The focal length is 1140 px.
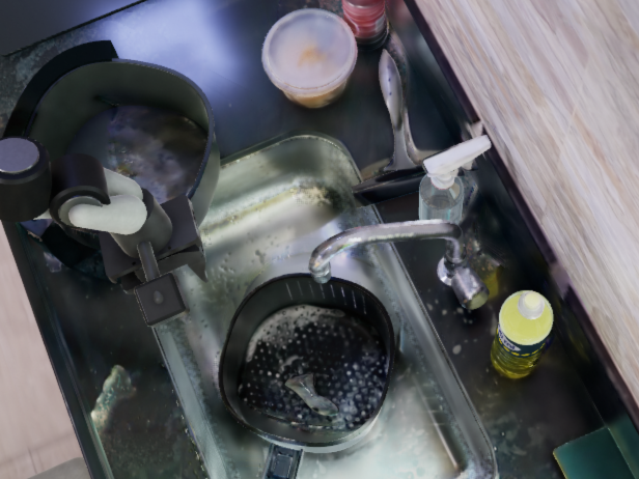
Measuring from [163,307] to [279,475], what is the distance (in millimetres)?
359

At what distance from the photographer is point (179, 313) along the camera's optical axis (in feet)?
3.629

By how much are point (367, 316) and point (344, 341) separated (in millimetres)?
49

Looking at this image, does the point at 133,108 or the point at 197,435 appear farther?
the point at 133,108

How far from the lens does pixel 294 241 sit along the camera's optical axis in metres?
1.590

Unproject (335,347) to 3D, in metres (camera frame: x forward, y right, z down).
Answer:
(1.527, 0.022, 0.145)

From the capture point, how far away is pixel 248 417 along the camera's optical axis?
4.911 feet

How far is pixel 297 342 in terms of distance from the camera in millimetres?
1534

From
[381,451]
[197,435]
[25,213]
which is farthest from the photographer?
[381,451]

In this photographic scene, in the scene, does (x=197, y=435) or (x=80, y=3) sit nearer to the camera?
(x=197, y=435)

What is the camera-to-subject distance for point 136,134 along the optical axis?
1.474 m

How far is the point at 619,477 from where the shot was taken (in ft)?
4.190

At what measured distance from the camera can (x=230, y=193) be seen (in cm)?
155.5

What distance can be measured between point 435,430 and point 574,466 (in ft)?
0.785

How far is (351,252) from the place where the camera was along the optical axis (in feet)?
5.170

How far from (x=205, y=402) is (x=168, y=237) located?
1.338 ft

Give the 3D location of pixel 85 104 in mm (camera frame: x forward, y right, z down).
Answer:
(1456, -299, -173)
